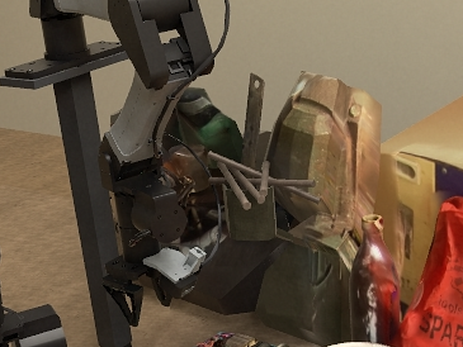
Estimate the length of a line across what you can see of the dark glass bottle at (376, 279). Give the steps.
Physical size ≈ 7.4 cm
Opposite edges: (348, 280), (399, 279)
Apparent size = √((399 - 348)² + (280 - 279)²) = 51 px
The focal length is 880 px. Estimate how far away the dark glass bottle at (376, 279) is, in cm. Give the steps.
Distance = focal length × physical size / apparent size = 880 × 7.4 / 51 = 127.7 cm
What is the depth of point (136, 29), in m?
1.02
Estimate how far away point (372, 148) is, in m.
1.34
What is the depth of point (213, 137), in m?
1.69
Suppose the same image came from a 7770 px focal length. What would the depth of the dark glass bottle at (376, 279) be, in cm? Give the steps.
Distance = focal length × physical size / apparent size = 7770 × 7.4 / 51 = 1127.4 cm
